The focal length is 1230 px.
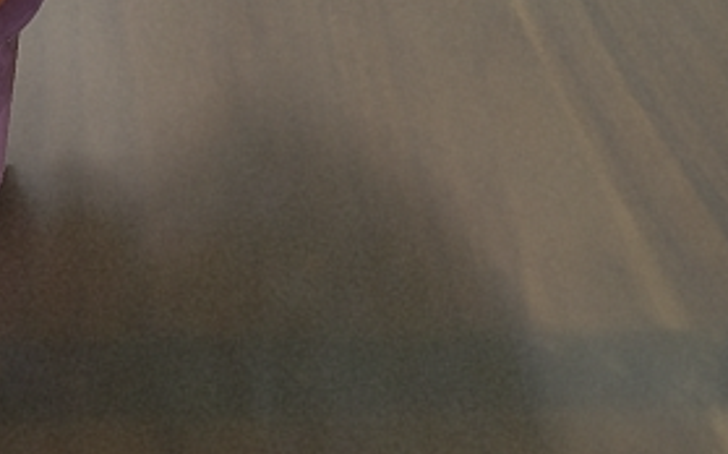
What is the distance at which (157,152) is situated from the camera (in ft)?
0.83

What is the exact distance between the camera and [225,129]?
264 mm

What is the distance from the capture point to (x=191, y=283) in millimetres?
228

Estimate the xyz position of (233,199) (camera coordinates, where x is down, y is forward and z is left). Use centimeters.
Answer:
(-0.6, 24.8, 2.6)

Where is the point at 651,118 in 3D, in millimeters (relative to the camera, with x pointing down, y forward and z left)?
(-25, 293, -66)

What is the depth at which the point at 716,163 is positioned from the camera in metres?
0.28

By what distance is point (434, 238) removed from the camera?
24.9 centimetres

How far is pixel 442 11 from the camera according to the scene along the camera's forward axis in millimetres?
314

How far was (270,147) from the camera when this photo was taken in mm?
262

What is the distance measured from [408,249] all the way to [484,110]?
0.176ft

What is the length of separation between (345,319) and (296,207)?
0.03 meters

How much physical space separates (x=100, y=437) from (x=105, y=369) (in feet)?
0.05

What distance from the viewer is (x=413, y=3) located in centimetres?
31.5

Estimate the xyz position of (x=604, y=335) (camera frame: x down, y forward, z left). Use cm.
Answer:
(2.0, 23.6, -4.5)

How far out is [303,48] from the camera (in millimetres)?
292

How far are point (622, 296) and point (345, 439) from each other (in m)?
0.07
